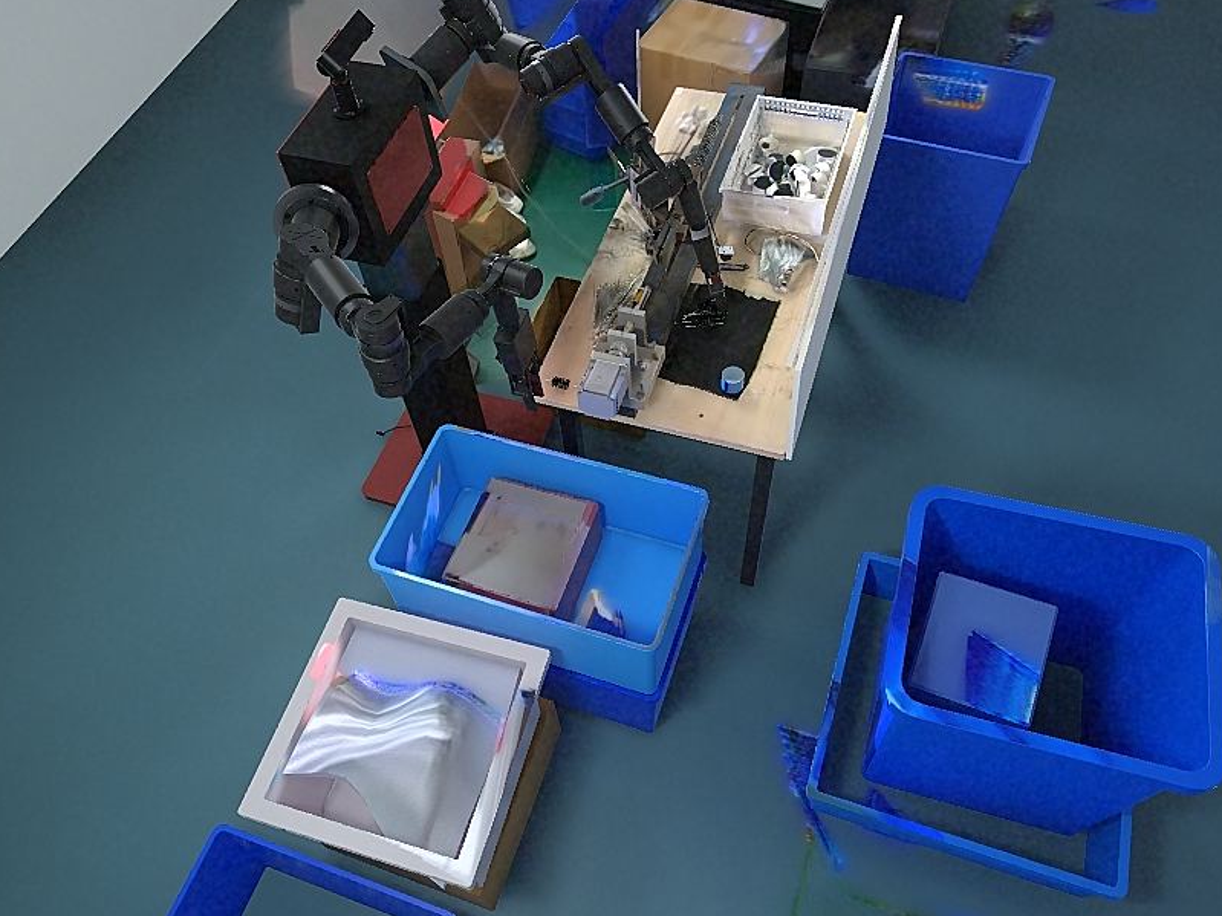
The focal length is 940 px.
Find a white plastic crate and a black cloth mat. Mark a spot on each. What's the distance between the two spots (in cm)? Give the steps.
White plastic crate: pixel (770, 126), depth ≈ 256.9 cm
Black cloth mat: pixel (741, 340), depth ≈ 221.5 cm
Difference in the image plane ≈ 66.1 cm
Depth difference = 256.9 - 221.5 = 35.4 cm
Total distance = sqrt(difference in the image plane^2 + depth difference^2) = sqrt(66.1^2 + 35.4^2) = 75.0 cm
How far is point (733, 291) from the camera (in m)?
2.301
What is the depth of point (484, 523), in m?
2.259
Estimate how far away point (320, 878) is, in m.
2.164
